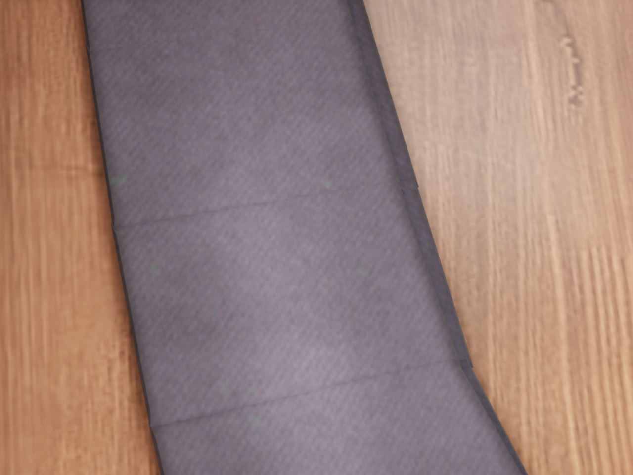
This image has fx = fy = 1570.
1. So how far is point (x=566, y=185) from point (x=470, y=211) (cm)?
4.3
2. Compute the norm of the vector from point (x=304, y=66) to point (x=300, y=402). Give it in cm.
14.4
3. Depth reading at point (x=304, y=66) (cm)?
65.2
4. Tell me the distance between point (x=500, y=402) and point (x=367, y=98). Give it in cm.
13.6
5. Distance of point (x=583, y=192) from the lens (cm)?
64.9
